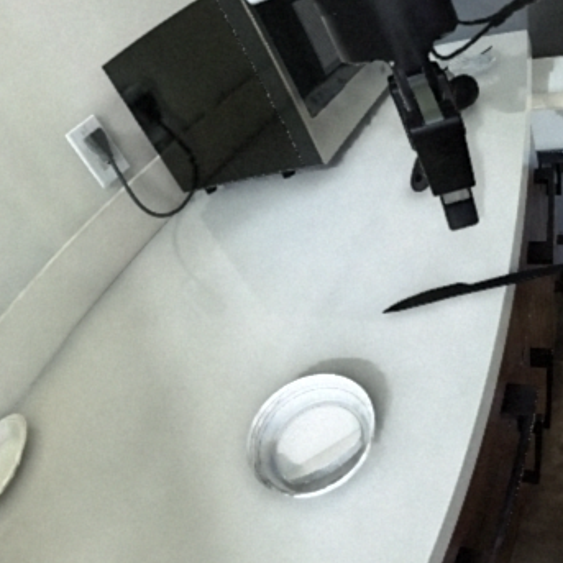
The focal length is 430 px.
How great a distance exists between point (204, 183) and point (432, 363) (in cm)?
54.0

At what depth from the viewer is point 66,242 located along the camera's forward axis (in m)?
0.64

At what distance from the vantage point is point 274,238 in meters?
0.53

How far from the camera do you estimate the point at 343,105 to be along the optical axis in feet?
2.01

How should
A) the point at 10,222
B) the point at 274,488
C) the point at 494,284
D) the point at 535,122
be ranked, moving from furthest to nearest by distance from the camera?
the point at 535,122 → the point at 10,222 → the point at 494,284 → the point at 274,488

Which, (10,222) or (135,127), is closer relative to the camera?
(10,222)

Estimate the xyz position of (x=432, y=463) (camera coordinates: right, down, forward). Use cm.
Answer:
(9.1, 11.0, 23.5)

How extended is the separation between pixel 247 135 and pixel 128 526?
0.51m

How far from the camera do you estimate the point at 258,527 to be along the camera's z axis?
0.25 m

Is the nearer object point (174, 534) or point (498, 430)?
point (174, 534)

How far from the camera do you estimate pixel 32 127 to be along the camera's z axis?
0.58 m

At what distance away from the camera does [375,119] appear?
0.70m

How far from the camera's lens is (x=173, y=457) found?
1.108ft

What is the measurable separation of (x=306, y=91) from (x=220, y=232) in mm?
234

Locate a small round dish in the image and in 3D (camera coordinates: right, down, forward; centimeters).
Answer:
[281, 452], at (0.0, 12.1, 29.2)

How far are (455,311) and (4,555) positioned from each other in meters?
0.51

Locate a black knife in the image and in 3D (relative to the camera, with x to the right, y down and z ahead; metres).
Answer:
(412, 301), at (0.107, 0.016, 0.341)

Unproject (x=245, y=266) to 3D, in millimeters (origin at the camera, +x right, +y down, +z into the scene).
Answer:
(-43, -18, 515)

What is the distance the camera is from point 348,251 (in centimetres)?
44.0
